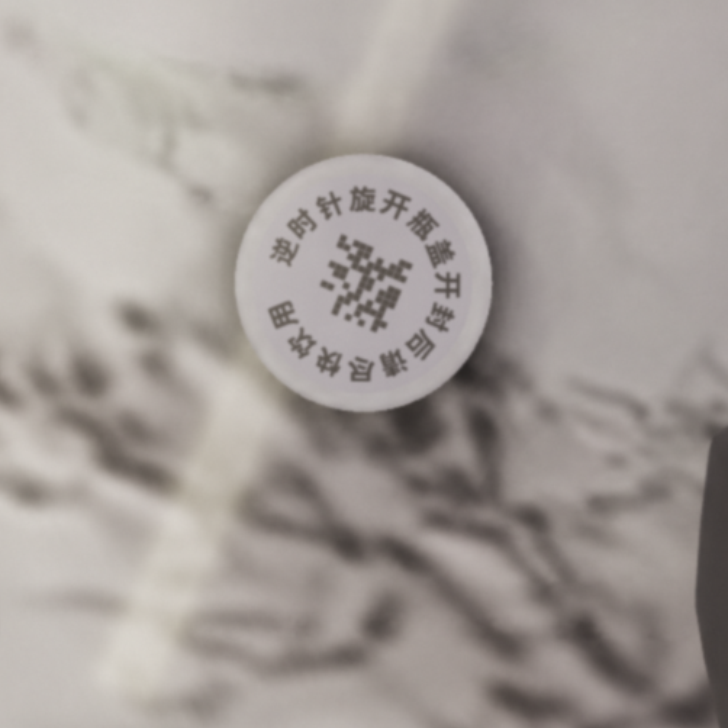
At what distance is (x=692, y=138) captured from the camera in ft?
0.484

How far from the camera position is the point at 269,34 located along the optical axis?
14.9 centimetres

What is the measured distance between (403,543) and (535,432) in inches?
0.84

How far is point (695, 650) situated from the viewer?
154mm

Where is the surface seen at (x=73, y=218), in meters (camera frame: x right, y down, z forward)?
(-0.036, -0.018, 0.152)

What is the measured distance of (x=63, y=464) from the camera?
0.155m

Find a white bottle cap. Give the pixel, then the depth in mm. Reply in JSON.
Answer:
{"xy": [322, 309], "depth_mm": 140}

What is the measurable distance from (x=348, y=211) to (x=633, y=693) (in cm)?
7.0

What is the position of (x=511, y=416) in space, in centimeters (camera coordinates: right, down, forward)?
(1.8, 0.6, 15.2)

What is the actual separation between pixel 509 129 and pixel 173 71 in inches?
1.64

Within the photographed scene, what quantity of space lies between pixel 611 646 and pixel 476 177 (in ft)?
0.197

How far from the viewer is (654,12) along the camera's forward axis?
0.146 m

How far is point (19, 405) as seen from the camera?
15.5 cm

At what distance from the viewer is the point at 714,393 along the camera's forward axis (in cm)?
15.1

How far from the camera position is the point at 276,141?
15.0 centimetres
